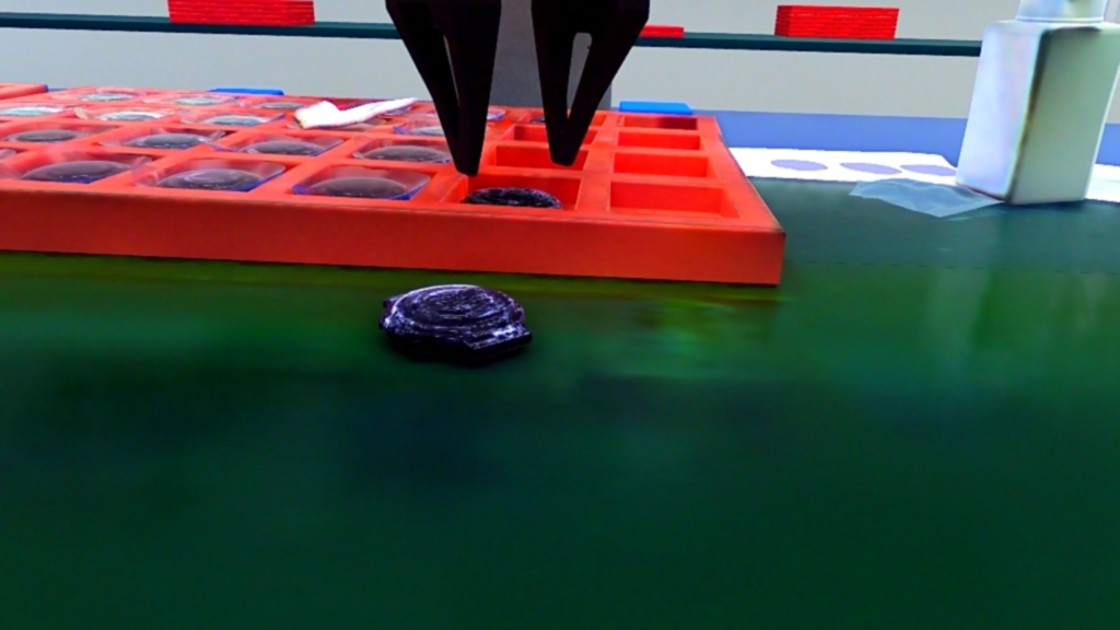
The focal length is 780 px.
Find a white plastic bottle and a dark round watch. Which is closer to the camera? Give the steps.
White plastic bottle: at (1064, 73), depth ≈ 44.1 cm
Dark round watch: at (436, 322), depth ≈ 24.7 cm
Depths: 24.7 < 44.1
Closer to the camera: dark round watch
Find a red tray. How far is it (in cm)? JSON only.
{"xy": [667, 222], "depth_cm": 31.8}
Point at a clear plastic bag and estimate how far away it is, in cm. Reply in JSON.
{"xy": [932, 198], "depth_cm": 44.6}
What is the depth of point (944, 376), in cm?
24.5
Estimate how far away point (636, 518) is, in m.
0.173
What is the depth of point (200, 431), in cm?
20.3
